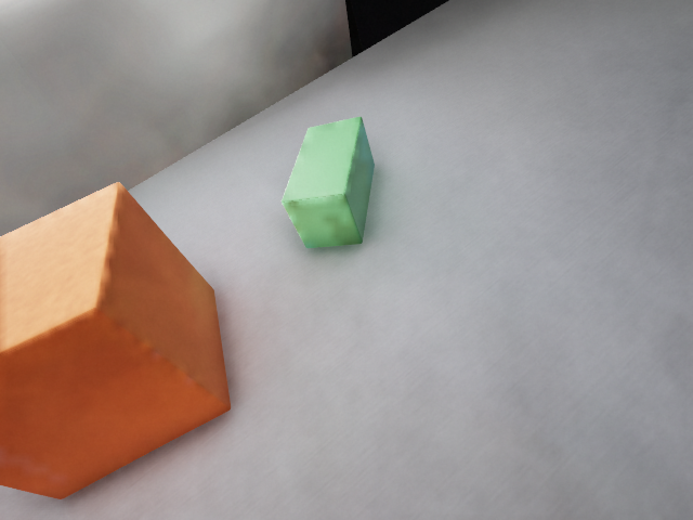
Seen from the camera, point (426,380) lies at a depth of 0.105 m.
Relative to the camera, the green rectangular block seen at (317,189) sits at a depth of 0.138 m.
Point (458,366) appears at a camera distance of 0.105 m.
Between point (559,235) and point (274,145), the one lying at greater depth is point (274,145).
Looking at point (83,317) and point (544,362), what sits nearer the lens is point (83,317).
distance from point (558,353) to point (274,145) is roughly 0.203 m
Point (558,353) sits 0.099 m from the camera.
